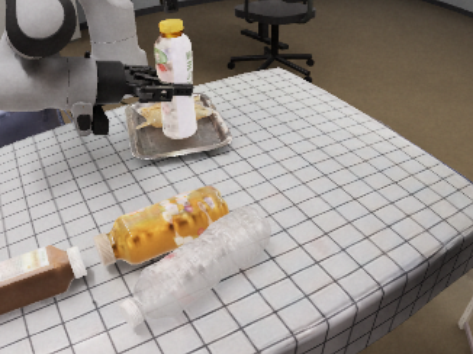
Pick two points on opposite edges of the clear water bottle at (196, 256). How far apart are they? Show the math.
True size ≈ 6.0 cm
Edges: (187, 242), (215, 284)
Size in pixels = sqrt((215 - 187)^2 + (284 - 242)^2) = 50 px
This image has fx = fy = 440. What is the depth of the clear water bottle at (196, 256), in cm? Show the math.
Depth = focal length * true size / size in pixels = 440 * 6.0 / 50 = 52.8 cm
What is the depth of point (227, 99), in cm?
96.4
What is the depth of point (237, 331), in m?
0.505
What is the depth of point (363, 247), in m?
0.606
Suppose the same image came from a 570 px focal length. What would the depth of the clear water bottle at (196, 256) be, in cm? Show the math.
Depth = focal length * true size / size in pixels = 570 * 6.0 / 50 = 68.4 cm
